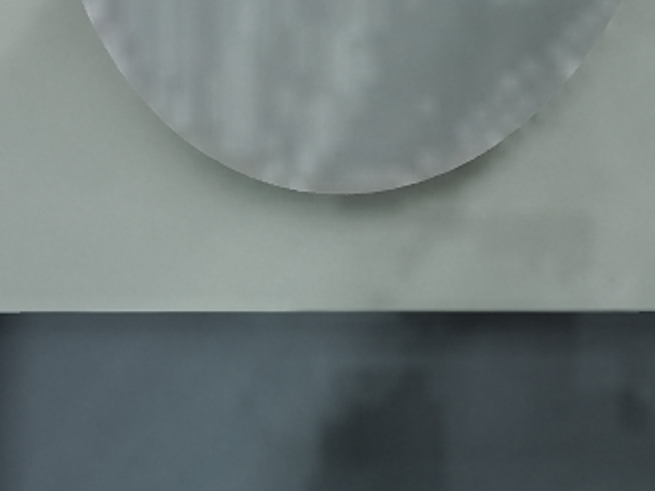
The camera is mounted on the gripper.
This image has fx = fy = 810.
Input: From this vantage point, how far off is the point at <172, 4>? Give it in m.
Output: Approximately 0.110 metres
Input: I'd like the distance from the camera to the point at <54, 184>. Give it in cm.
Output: Approximately 18.4 centimetres
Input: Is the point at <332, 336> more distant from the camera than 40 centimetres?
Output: Nope
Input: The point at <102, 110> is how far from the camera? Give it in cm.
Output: Approximately 18.8 centimetres
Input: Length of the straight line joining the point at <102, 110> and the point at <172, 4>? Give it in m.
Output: Approximately 0.084 metres
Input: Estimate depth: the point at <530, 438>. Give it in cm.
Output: Approximately 23.3 centimetres
